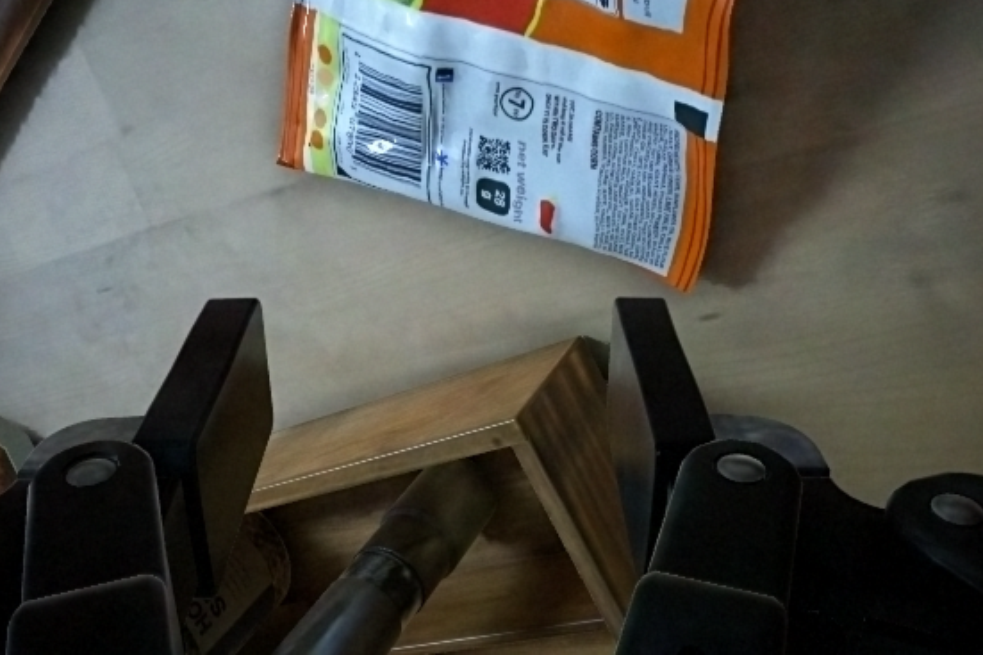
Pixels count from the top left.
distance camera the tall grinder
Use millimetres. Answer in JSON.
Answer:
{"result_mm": 307}
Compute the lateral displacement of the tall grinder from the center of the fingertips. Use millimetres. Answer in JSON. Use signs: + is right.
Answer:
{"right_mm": -15}
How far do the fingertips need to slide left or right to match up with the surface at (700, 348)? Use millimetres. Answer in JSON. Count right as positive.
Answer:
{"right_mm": 70}
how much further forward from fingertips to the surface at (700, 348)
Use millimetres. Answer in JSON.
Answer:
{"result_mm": 133}
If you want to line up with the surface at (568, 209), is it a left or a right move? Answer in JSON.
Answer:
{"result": "right"}
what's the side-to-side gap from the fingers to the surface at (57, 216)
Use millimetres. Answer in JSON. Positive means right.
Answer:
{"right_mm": -153}
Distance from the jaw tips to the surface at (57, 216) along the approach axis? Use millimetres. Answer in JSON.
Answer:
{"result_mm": 233}
